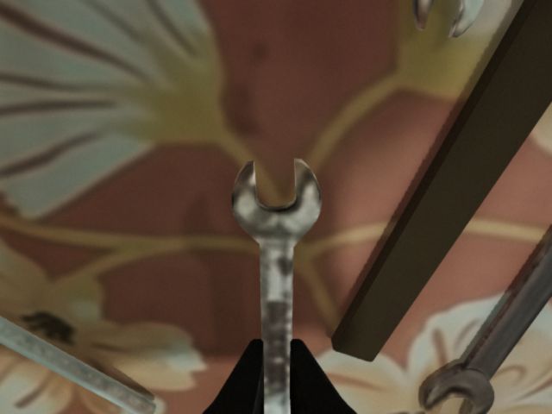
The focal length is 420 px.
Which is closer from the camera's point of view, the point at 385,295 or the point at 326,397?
the point at 326,397

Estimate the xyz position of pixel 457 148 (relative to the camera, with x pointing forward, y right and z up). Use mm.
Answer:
(98, 42, 13)

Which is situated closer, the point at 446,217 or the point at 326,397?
the point at 326,397

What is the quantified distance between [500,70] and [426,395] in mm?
96

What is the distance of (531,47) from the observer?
89mm

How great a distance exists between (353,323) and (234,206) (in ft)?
0.164

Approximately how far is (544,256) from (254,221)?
0.079 metres

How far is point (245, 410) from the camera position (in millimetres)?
73

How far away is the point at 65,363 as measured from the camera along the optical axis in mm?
114

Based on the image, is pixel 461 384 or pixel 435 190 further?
pixel 461 384

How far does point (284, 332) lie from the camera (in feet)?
0.349

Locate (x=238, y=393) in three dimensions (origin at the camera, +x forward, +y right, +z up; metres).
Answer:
(0.079, -0.007, -0.035)

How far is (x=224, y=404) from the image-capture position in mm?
75

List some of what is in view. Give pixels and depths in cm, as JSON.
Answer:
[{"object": "silver wrench", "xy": [275, 304], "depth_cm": 10.3}, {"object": "flat dark brown bar", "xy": [442, 220], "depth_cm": 10.5}, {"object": "dark wrench", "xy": [511, 321], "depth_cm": 12.0}]

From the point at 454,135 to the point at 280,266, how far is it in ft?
0.165

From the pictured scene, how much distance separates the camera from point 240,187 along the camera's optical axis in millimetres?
90

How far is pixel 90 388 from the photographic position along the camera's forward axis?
0.118 m

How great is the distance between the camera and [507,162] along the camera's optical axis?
0.099 metres
